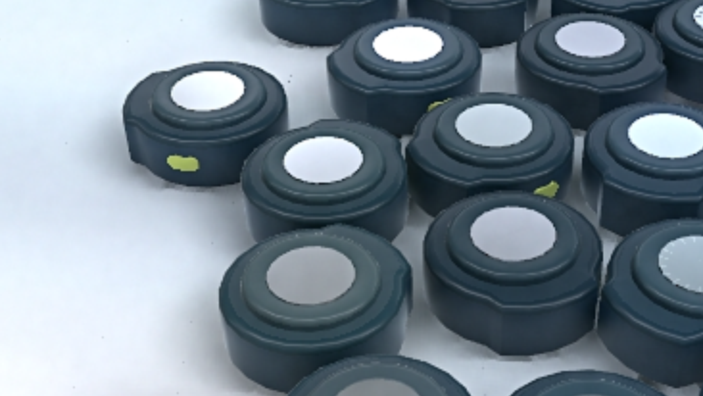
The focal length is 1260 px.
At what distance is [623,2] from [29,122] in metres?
0.124

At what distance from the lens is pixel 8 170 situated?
0.798 ft

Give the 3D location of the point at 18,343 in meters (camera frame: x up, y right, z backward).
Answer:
(-0.023, -0.054, -0.205)

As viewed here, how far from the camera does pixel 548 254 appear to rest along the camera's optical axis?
0.196 m

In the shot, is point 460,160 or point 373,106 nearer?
point 460,160

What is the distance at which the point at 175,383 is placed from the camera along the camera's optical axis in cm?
19.6

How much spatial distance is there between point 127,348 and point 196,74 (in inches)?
2.50

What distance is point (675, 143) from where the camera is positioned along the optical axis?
21.9cm

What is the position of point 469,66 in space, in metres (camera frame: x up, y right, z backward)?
(0.026, 0.023, -0.245)

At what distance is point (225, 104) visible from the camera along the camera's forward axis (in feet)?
0.770

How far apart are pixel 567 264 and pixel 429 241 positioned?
23mm

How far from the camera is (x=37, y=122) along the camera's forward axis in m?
0.256

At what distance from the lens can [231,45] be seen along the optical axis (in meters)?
0.277

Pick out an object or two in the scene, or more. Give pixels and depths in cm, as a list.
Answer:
- dark cap (296, 327): 18.7 cm

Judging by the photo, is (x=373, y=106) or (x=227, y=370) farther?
(x=373, y=106)

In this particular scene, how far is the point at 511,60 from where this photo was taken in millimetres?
267

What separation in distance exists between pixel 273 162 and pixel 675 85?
0.086 metres
